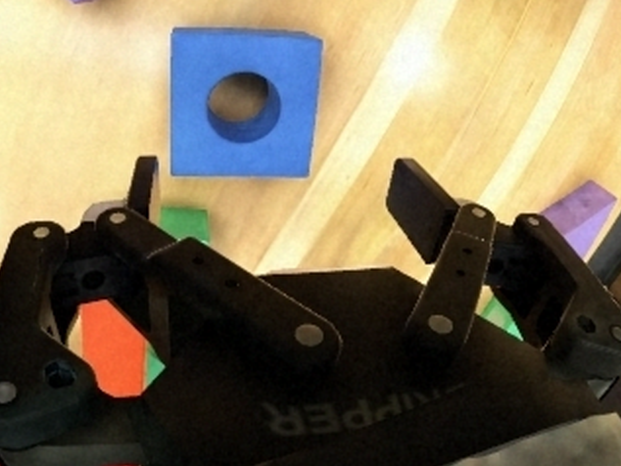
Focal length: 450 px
From where this photo was taken, how far away is the blue square block located at (261, 149)?
1. 17 inches
2. 9 inches
Answer: 2. 9 inches
How far from the blue square block located at (261, 149) is the spot at pixel (569, 237)?
1. 11 inches
2. 5 inches
3. 1 inch
4. 3 inches
Answer: 1. 11 inches
So how far is the spot at pixel (220, 233) from the spot at pixel (279, 159)?
1. 1 inch
2. 2 inches
3. 3 inches
Answer: 3. 3 inches
depth of the spot at pixel (447, 320)
1. 7 inches
2. 3 inches
3. 5 inches
4. 10 inches
Answer: 2. 3 inches
Give me the range from the camera to the spot at pixel (279, 159).
1. 5 inches
2. 35 inches
3. 9 inches
4. 18 inches
Answer: 3. 9 inches
How far is the spot at pixel (220, 233) from me, looking through this camera?
1. 12 inches
2. 4 inches
3. 7 inches
Answer: 1. 12 inches
